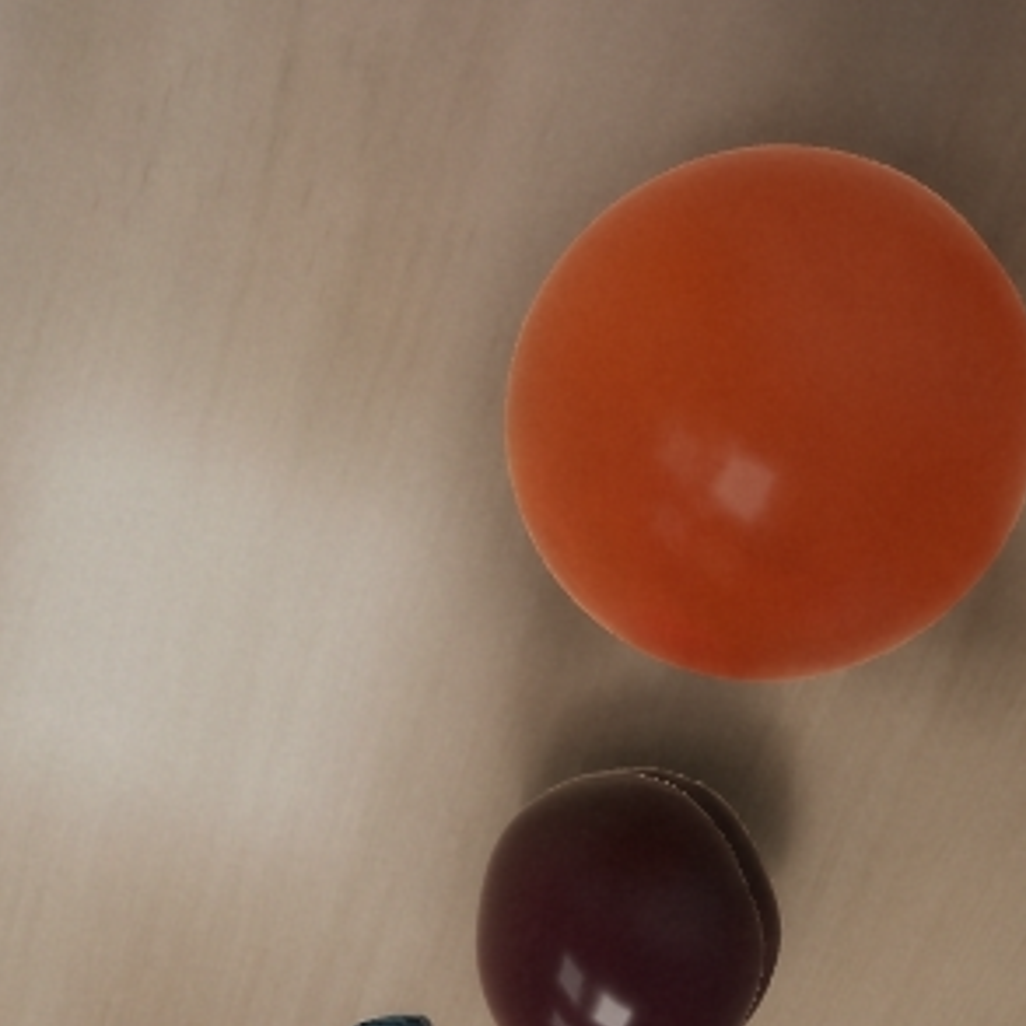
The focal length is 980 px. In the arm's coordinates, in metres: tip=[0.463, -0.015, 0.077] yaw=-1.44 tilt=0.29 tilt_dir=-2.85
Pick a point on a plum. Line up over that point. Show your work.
Plum: at (569, 922)
Spot straight below the gripper: (505, 960)
Offset right in the picture ≈ 0.010 m
Offset up in the picture ≈ 0.009 m
Picture right, in the arm's axes = (cos(yaw), sin(yaw)) = (cos(-1.44), sin(-1.44)) = (0.130, -0.991)
Picture up, in the arm's axes = (-sin(yaw), cos(yaw)) = (0.991, 0.130)
Move = offset right × picture right + offset up × picture up = 0.010 × (0.130, -0.991) + 0.009 × (0.991, 0.130) = (0.010, -0.009) m
Goal = tip + move = (0.463, -0.015) + (0.010, -0.009) = (0.473, -0.024) m
Length of the move = √(0.010² + (-0.009)²) = 0.013 m
Lined up already (within 0.02 m)? 0.013 < 0.02, so yes
